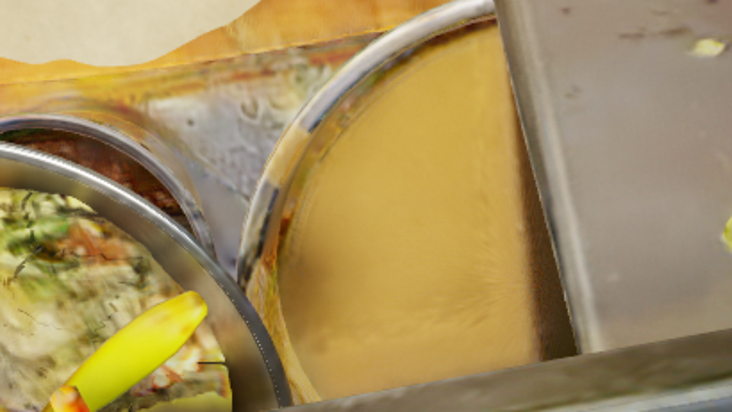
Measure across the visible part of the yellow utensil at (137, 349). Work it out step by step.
True span ≈ 2.5 cm
Edges: (120, 328), (155, 370)
Span in pixels = √((155 − 120)² + (370 − 328)²) = 55 px
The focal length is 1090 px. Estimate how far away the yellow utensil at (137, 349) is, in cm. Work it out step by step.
Distance = focal length × true span / span in pixels = 1090 × 2.5 / 55 = 49.5 cm
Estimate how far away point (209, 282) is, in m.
0.49
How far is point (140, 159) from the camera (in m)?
0.50
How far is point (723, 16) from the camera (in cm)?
39.6
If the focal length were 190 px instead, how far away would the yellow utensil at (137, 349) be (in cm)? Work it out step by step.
Distance = focal length × true span / span in pixels = 190 × 2.5 / 55 = 8.6 cm
